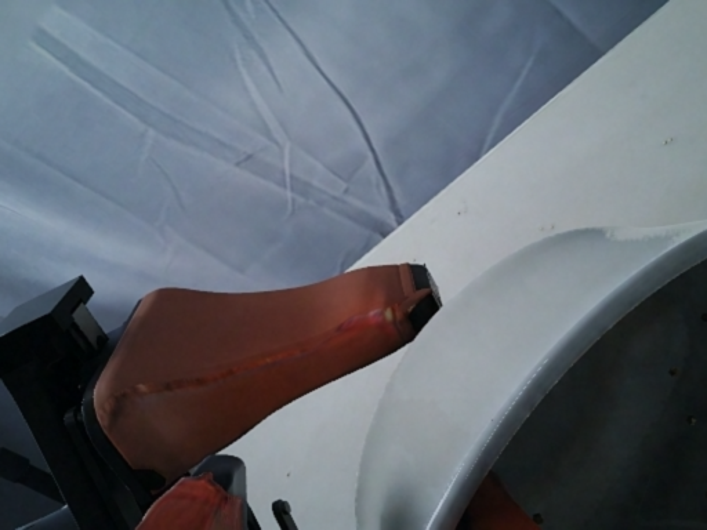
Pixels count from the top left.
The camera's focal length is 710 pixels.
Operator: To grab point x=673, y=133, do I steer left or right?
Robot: right
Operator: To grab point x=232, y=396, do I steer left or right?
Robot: left
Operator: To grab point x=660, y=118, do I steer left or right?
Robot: right
